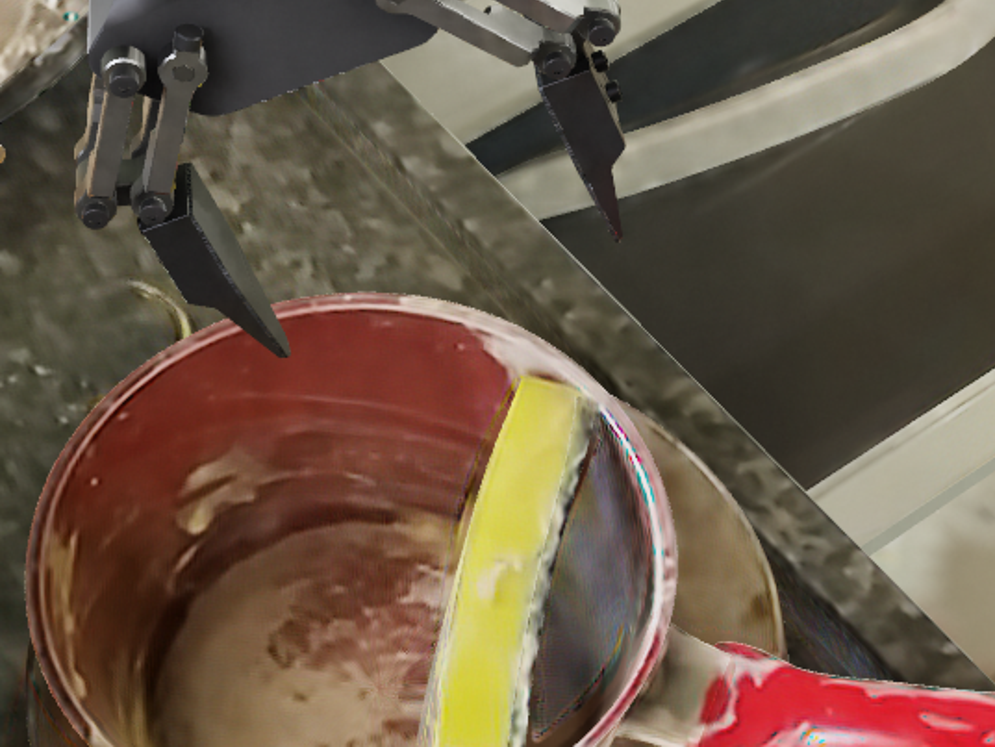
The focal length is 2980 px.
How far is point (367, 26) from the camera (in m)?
0.676
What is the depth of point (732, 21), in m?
1.272
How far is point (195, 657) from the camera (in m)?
0.858
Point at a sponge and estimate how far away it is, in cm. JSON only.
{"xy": [506, 547], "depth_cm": 79.7}
